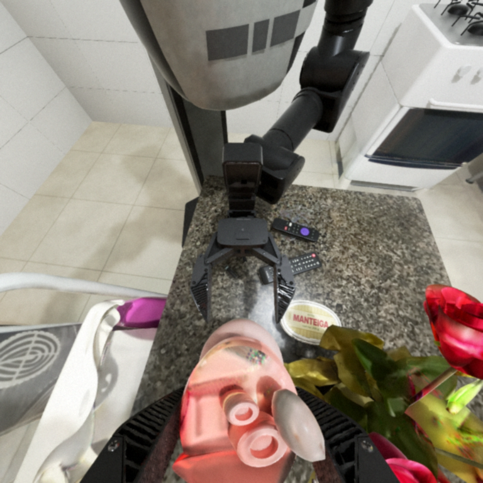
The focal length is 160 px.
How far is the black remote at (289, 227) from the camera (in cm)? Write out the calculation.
Physical size ≈ 13.8 cm
Edges: (273, 222), (318, 237)
Size in the image = √((318 − 273)² + (237 − 222)²) = 47 px
Depth = focal length × physical size / size in the image = 160 × 13.8 / 47 = 47.0 cm
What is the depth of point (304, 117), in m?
0.352
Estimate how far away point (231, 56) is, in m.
0.204
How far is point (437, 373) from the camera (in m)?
0.186
